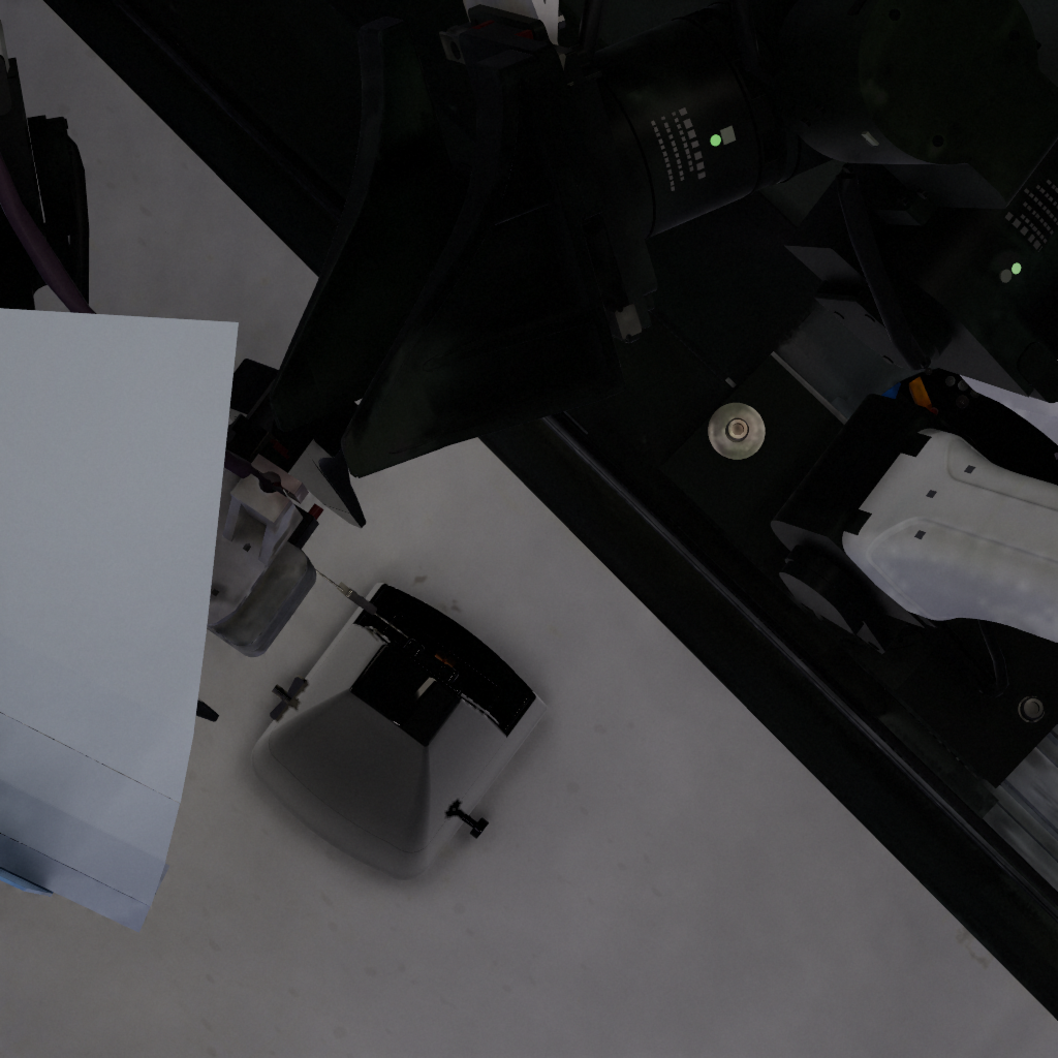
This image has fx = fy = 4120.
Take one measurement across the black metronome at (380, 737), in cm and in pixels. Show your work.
True span: about 11.3 cm
Endpoints: (327, 841), (444, 614)
Span in the image = sqrt((444 - 327)^2 + (841 - 614)^2) = 255 px
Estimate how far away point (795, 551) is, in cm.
167.1
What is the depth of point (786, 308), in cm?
181.5
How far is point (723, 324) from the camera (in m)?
1.81
